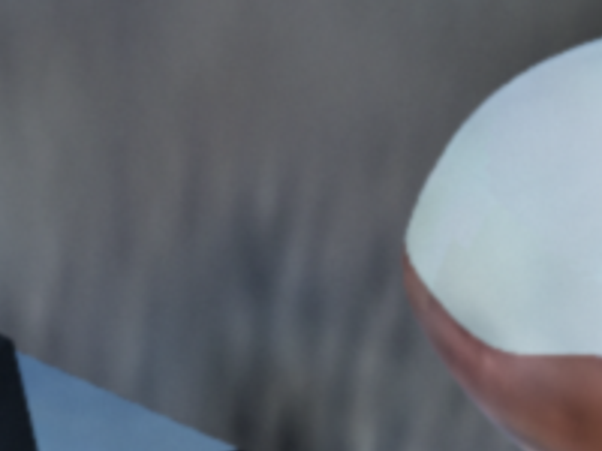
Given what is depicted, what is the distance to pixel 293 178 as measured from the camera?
0.211 metres

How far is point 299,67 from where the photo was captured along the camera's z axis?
20.1cm

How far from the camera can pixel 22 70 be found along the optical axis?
218mm

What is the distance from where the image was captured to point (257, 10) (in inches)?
7.83

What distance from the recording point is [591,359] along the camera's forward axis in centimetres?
14.5

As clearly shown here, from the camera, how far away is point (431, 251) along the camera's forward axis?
0.161m

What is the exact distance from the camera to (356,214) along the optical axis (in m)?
0.210

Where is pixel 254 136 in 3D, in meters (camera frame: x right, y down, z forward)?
(-0.005, -0.009, 0.209)

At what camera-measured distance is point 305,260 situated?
21.7 centimetres

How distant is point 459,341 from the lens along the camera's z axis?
15.8 cm
